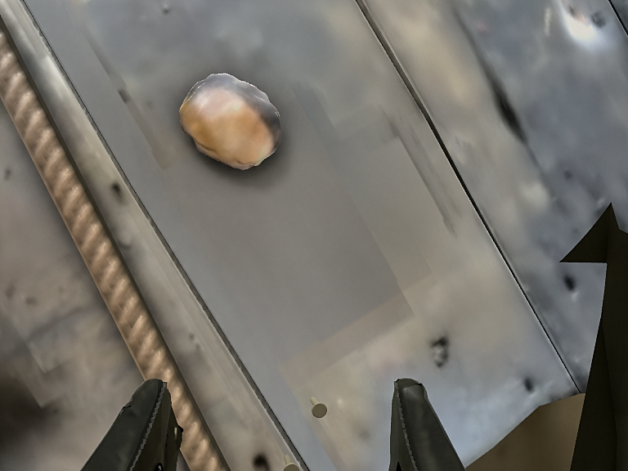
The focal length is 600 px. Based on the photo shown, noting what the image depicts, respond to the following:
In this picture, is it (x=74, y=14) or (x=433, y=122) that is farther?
(x=433, y=122)

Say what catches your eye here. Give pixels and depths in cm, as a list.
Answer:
- long ribbed rod (58, 172): 22.6 cm

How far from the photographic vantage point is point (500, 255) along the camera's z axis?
0.900 ft

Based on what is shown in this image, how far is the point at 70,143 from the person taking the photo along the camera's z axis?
0.240m

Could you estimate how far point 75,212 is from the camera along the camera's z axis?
0.745ft

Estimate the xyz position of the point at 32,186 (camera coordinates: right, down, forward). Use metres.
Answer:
(-0.111, -0.019, 0.238)

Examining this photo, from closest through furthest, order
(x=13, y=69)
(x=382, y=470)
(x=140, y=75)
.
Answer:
(x=13, y=69)
(x=140, y=75)
(x=382, y=470)

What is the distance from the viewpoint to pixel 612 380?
18 millimetres

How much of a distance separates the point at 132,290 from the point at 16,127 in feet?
0.248

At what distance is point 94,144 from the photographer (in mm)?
241

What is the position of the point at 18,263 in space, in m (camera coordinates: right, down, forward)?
(-0.116, 0.011, 0.237)

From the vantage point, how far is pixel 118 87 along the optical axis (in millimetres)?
244

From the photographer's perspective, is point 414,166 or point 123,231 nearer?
point 123,231

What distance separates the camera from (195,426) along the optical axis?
235 mm

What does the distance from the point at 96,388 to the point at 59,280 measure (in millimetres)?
46

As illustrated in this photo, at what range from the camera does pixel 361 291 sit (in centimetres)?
26.3

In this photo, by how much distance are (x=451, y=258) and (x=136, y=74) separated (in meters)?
0.156

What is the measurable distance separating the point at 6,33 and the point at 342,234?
153 millimetres
